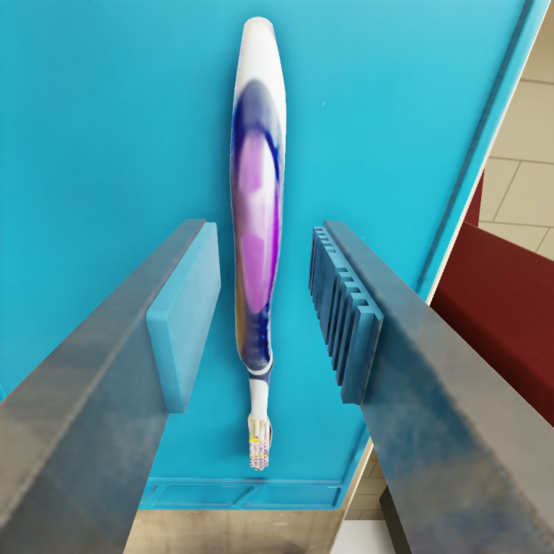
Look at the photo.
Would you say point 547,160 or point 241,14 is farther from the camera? point 547,160
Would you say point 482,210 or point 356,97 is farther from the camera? point 482,210
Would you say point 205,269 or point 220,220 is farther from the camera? point 220,220
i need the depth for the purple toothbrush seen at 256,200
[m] 0.087
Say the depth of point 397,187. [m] 0.101
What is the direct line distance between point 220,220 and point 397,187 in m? 0.066
